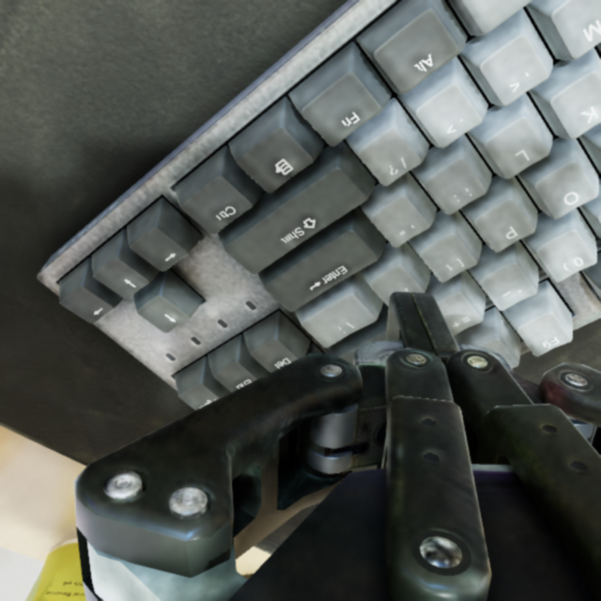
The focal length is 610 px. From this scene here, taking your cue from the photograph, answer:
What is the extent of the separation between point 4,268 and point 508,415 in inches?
8.17

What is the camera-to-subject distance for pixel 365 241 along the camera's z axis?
190mm

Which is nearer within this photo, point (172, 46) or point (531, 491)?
point (531, 491)

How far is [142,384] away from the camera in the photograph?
0.28 meters

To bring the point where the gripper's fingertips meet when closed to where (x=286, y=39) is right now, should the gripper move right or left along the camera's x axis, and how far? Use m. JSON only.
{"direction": "left", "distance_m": 0.034}

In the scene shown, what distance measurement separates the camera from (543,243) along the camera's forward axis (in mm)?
183

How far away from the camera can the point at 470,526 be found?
77 millimetres

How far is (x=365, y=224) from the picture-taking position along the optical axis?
192 millimetres

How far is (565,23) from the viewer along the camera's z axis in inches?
5.79

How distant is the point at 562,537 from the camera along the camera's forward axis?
0.08 meters

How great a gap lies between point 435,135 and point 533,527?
4.38 inches

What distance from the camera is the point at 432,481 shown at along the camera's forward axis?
0.09 m

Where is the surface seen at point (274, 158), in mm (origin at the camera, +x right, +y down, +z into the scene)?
(-7, -41, 175)

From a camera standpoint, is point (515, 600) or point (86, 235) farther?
point (86, 235)

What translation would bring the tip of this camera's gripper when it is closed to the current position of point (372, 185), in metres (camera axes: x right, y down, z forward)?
(-0.009, -0.041, 0.011)

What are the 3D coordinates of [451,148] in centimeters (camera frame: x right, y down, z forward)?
(4.3, -4.3, 17.4)

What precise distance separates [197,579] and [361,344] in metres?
0.14

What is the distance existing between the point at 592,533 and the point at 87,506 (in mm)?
67

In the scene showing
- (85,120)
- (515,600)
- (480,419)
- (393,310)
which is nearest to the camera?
(515,600)

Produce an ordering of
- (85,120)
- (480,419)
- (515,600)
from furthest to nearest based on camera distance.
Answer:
(85,120)
(480,419)
(515,600)

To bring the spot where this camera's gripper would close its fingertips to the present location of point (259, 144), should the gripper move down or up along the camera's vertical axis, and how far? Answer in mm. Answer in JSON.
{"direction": "up", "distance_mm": 50}

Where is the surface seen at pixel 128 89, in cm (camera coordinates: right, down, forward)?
(-5.4, -6.6, 19.1)

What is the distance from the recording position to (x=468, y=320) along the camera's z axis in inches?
7.92

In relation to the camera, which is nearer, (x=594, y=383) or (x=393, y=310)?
(x=594, y=383)

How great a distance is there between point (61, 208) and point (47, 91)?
0.144ft

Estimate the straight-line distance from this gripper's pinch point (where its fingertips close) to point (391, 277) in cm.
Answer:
2.7

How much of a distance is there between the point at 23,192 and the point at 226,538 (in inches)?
6.84
